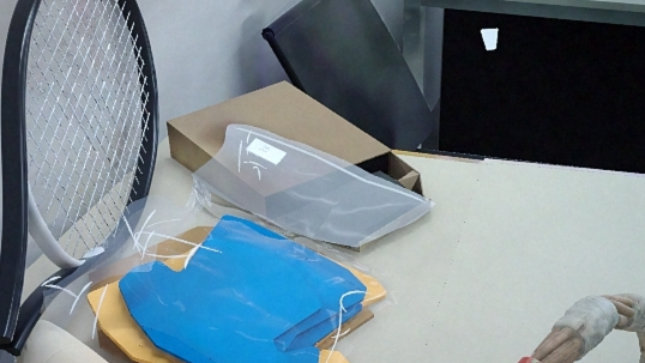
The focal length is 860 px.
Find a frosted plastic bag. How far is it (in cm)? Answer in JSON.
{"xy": [299, 195], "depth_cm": 85.8}
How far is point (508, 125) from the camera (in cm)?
229.0
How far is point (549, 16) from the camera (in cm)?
171.2
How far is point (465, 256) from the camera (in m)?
0.83
